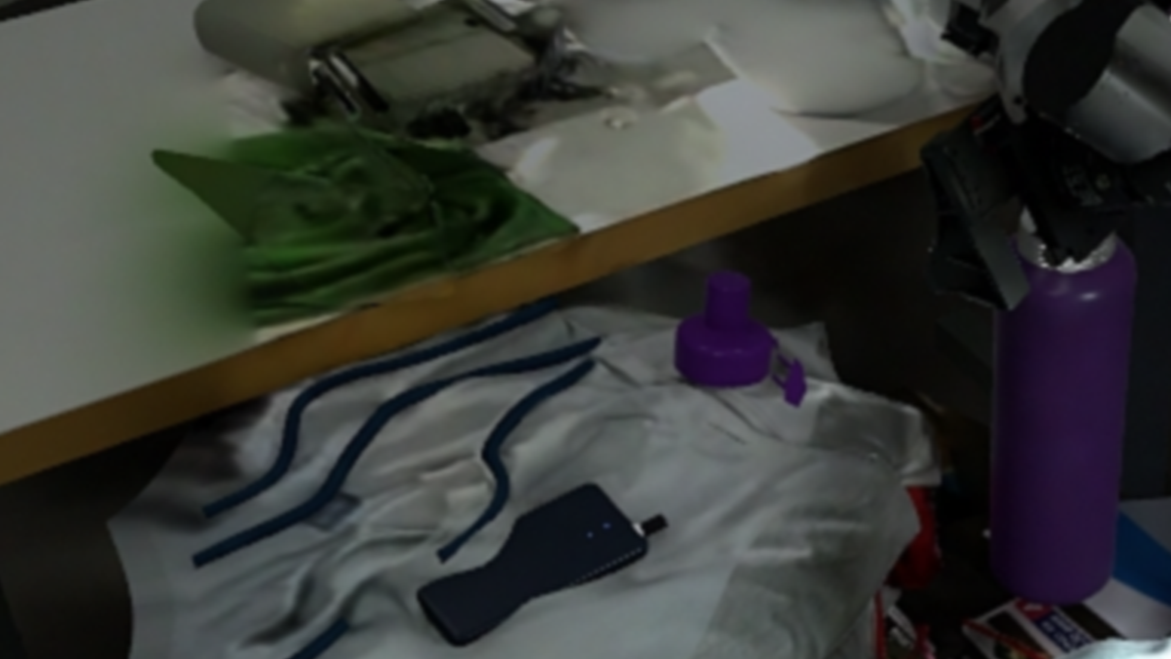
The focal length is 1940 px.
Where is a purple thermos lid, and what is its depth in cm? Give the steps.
Location: (749, 344)
Edge pixels: (726, 273), (726, 389)
Apparent span = 389 - 273 = 116 px
True span ≈ 7.9 cm
Depth = focal length * true span / apparent span = 1940 * 7.9 / 116 = 132.1 cm
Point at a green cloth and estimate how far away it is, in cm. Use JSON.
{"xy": [449, 237], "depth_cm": 135.2}
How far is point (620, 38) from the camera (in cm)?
161.3
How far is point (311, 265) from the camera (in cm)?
134.5
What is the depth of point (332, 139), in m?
1.501
